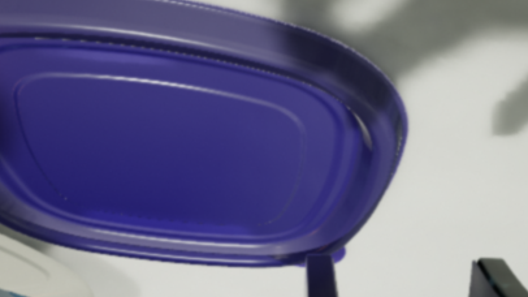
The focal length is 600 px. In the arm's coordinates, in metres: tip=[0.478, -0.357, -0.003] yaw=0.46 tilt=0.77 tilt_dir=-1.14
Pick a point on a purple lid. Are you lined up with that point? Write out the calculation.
Purple lid: pixel (182, 106)
Spot straight below the gripper: (394, 126)
Error right in the image ≈ -0.069 m
Error up in the image ≈ -0.005 m, ignoring height (the point only appears above the landing spot because of the viewpoint)
Image right, in the arm's axes = (cos(yaw), sin(yaw)) = (cos(0.46), sin(0.46)) = (0.896, 0.444)
Image up, in the arm's axes = (-sin(yaw), cos(yaw)) = (-0.444, 0.896)
Move = error right * image right + error up * image up = -0.069 * (0.896, 0.444) + (-0.005) * (-0.444, 0.896) = (-0.060, -0.035) m
Goal = tip + move = (0.478, -0.357) + (-0.060, -0.035) = (0.418, -0.392) m
Distance to move = sqrt((-0.060)^2 + (-0.035)^2) = 0.069 m
Lined up (within 0.02 m)? 0.069 >= 0.02, so no
